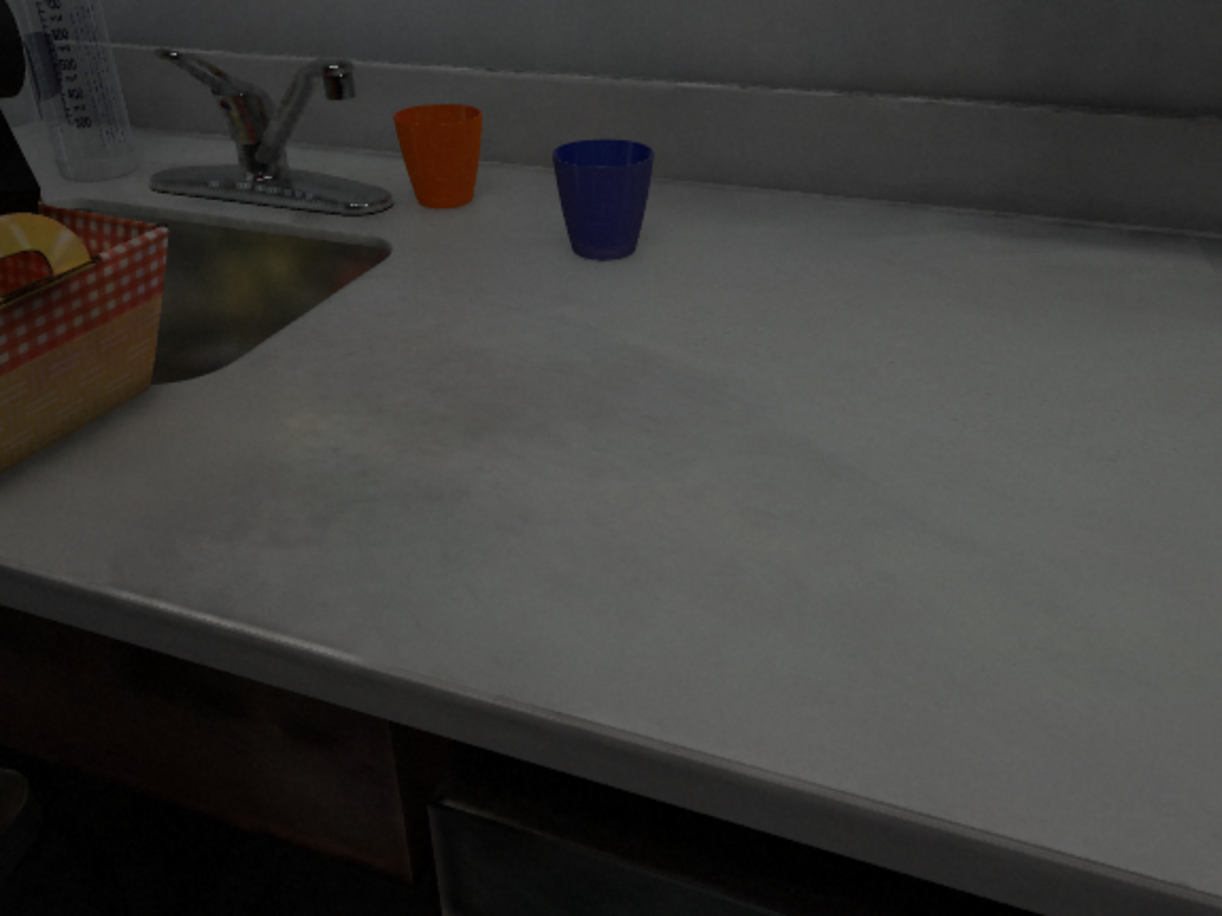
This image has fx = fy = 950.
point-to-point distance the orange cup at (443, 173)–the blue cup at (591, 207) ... 181 millimetres.
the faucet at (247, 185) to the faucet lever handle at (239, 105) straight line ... 75 millimetres.
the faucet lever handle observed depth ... 816 millimetres.
